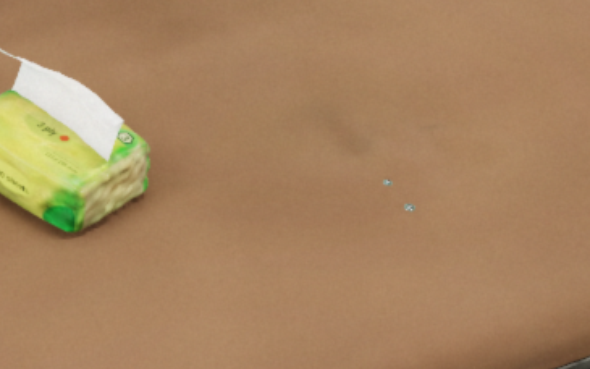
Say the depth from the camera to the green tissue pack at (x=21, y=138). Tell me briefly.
It's 6.0 ft away.
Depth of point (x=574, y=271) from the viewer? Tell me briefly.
Point (x=574, y=271) sits about 6.2 ft away.
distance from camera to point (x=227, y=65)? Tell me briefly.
It's about 6.8 ft away.
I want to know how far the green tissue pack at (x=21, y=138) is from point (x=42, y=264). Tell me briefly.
Best guess: 0.4 ft.
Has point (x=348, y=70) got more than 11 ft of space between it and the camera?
no
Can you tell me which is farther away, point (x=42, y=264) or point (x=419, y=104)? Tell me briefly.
Farther: point (x=419, y=104)
